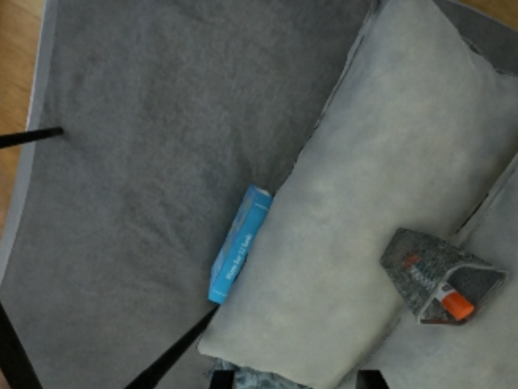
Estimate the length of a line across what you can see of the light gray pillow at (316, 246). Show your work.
Physical span ≈ 64.4 cm
Endpoints: (229, 361), (472, 42)
Span in the image = √((472 − 229)² + (361 − 42)²) = 401 px
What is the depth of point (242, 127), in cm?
57.8
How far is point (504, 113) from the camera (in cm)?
37.2
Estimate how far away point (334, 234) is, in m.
0.42
